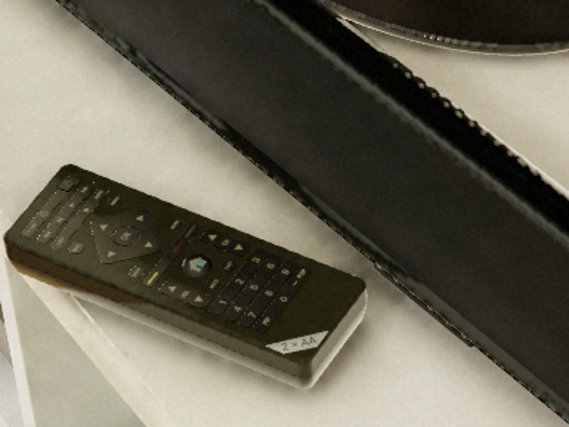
The distance between the camera and the black remote control at x=113, y=226 comes out to 1.54 m.
The distance between the camera and the spot at pixel x=297, y=248 comes out to 1.55 m.
In the real scene, the spot at pixel x=297, y=248 and the black remote control at x=113, y=226 are separated by 0.08 m, point to point.
The distance from the camera to the spot at pixel x=135, y=176 is 1.59 m.
Measured point to point, the spot at pixel x=76, y=423 and the spot at pixel x=142, y=55 are 0.30 m apart.
Checking the spot at pixel x=495, y=226 against the spot at pixel x=76, y=423, the one with less depth is the spot at pixel x=495, y=226.
The spot at pixel x=515, y=256 lies at roughly 1.44 m from the camera.
From the spot at pixel x=495, y=226 to the spot at pixel x=80, y=167 it is 0.21 m.
